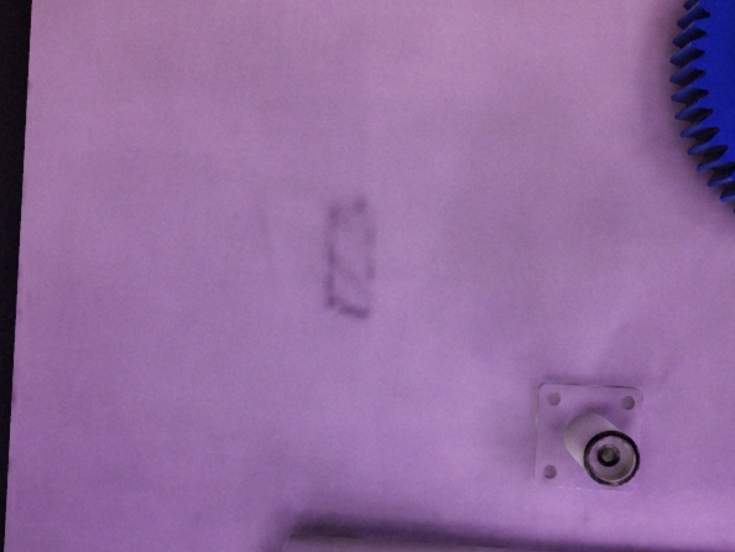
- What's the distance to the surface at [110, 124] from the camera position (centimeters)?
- 13.7 centimeters.
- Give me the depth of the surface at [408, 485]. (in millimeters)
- 134 millimeters.
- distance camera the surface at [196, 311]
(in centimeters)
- 13.6 centimeters.
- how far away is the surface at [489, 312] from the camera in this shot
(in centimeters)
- 13.3 centimeters.
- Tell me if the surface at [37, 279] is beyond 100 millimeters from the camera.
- Yes.
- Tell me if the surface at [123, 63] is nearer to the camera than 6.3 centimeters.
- No.
